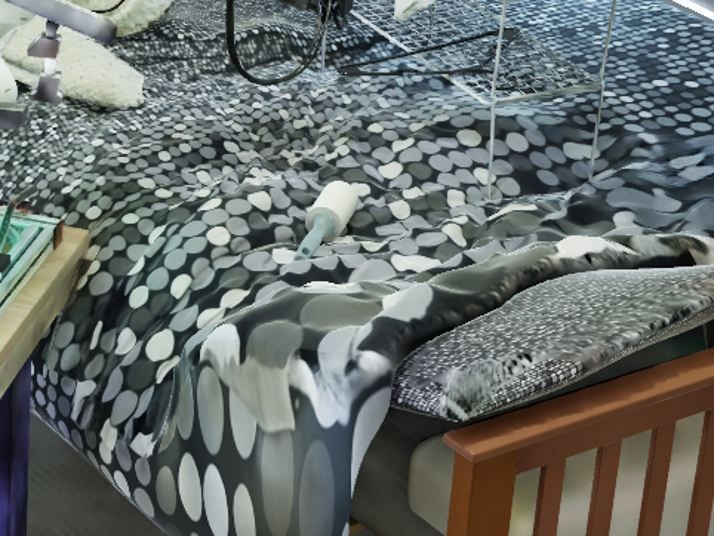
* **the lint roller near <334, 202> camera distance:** 4.10 metres
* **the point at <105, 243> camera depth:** 4.08 metres
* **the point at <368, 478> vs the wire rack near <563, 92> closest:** the point at <368, 478>
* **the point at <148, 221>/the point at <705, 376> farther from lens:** the point at <148, 221>
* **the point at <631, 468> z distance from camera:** 3.57 metres
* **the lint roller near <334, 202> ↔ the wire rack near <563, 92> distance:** 0.49 metres
